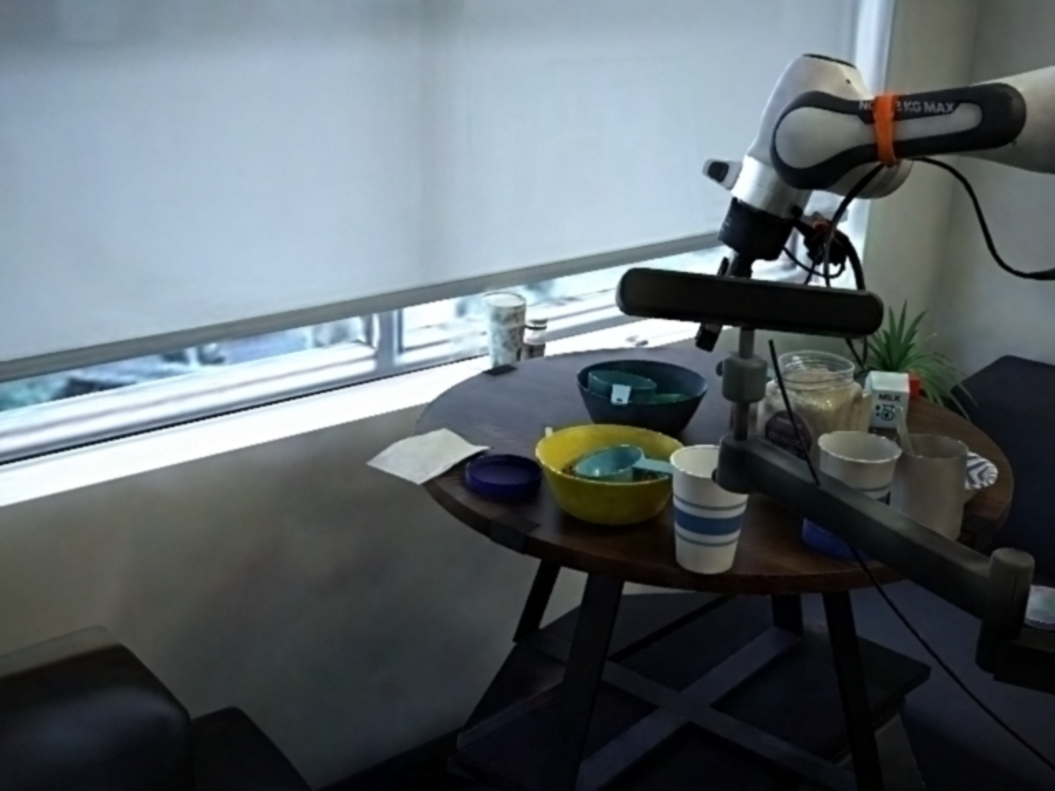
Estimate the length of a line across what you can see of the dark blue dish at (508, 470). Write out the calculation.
Physical span ≈ 9.0 cm
Edges: (466, 475), (542, 475)
Apparent span = 542 - 466 = 76 px
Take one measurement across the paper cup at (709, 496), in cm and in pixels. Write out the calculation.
Physical span ≈ 13.6 cm
Edges: (707, 445), (714, 573)
Apparent span = √((714 - 707)² + (573 - 445)²) = 128 px
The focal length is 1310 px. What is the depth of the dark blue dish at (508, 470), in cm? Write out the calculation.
Distance = focal length · physical span / apparent span = 1310 · 9.0 / 76 = 155.1 cm
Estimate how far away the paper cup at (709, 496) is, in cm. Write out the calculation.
Distance = focal length · physical span / apparent span = 1310 · 13.6 / 128 = 139.2 cm
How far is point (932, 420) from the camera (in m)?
1.800
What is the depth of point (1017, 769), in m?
2.263
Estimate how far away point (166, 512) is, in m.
2.095
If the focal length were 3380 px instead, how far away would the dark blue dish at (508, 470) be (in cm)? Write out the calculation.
Distance = focal length · physical span / apparent span = 3380 · 9.0 / 76 = 400.3 cm
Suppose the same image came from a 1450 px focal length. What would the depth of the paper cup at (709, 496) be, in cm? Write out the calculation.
Distance = focal length · physical span / apparent span = 1450 · 13.6 / 128 = 154.1 cm
